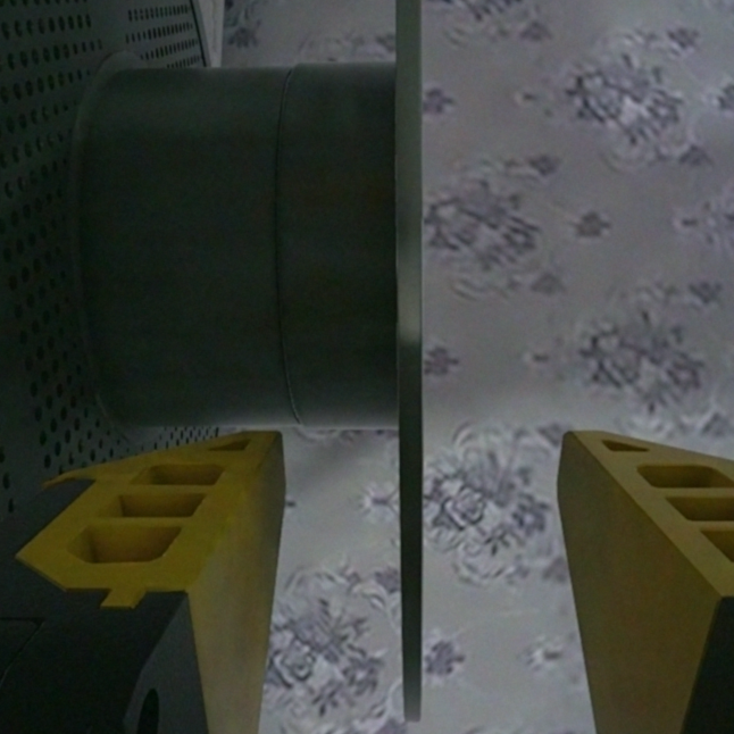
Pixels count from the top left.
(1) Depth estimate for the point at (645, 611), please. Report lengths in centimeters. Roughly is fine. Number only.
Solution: 10
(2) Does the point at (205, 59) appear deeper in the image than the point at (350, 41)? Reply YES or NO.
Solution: NO
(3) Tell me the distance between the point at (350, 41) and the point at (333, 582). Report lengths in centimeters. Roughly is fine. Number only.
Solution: 23
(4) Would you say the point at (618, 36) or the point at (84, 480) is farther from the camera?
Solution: point at (618, 36)
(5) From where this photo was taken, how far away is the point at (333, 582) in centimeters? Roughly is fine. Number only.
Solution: 34
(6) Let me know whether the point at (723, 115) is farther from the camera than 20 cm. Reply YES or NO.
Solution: YES
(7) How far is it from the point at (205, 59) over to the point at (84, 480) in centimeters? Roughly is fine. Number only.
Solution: 19
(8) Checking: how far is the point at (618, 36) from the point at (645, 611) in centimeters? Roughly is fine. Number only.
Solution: 34
